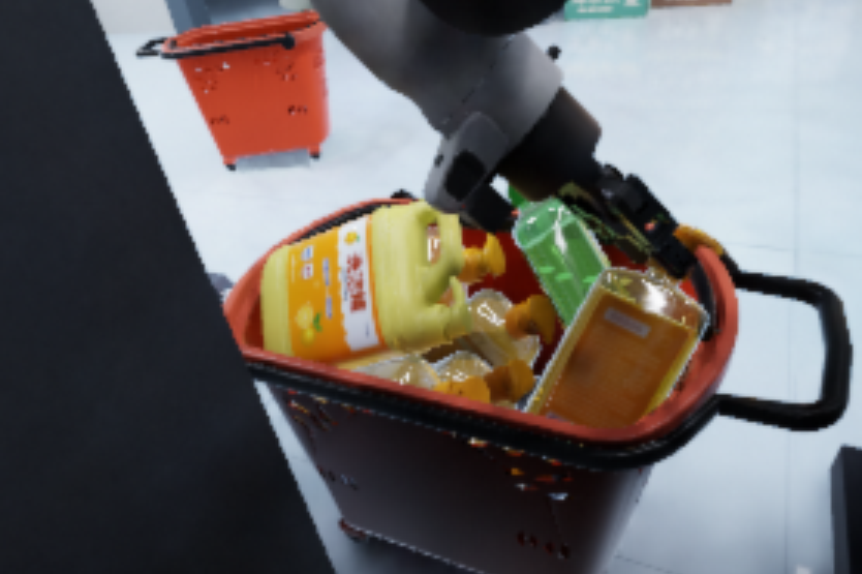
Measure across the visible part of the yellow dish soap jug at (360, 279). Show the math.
Real size ≈ 13.9 cm
Edges: (349, 223), (377, 362)
Size in pixels = √((377 − 349)² + (362 − 223)²) = 142 px
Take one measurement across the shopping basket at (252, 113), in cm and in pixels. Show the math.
Real size ≈ 43.2 cm
Edges: (227, 21), (249, 154)
Size in pixels = √((249 − 227)² + (154 − 21)²) = 135 px
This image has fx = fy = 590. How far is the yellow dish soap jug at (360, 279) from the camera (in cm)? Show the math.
Depth = focal length × real size / size in pixels = 590 × 13.9 / 142 = 57.8 cm
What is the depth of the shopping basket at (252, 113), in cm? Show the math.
Depth = focal length × real size / size in pixels = 590 × 43.2 / 135 = 188.8 cm
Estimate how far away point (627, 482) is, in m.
0.502
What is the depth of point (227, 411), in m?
0.264
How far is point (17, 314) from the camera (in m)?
0.174
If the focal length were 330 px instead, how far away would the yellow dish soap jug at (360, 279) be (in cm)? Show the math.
Depth = focal length × real size / size in pixels = 330 × 13.9 / 142 = 32.3 cm
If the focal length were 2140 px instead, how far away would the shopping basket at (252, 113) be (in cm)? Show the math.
Depth = focal length × real size / size in pixels = 2140 × 43.2 / 135 = 684.8 cm
